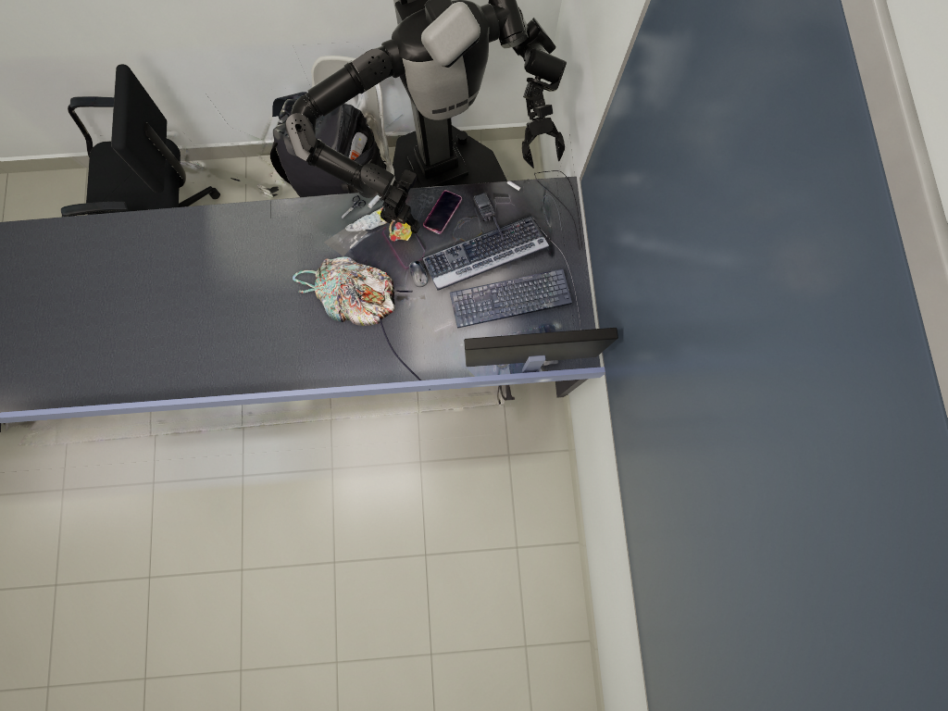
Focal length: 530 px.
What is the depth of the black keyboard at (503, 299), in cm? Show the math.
Actual size ≈ 44.1 cm
Edges: (453, 310), (567, 286)
Size in the image = sqrt((567 - 453)^2 + (310 - 286)^2) = 116 px
Depth = focal length * actual size / size in the image = 530 * 44.1 / 116 = 201.5 cm
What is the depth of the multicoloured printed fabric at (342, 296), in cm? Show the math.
Actual size ≈ 23.7 cm
Edges: (333, 320), (356, 262)
Size in the image = sqrt((356 - 333)^2 + (320 - 262)^2) = 62 px
Depth = focal length * actual size / size in the image = 530 * 23.7 / 62 = 202.6 cm
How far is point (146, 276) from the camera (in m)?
2.046
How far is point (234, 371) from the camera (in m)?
1.972
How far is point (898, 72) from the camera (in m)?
0.579
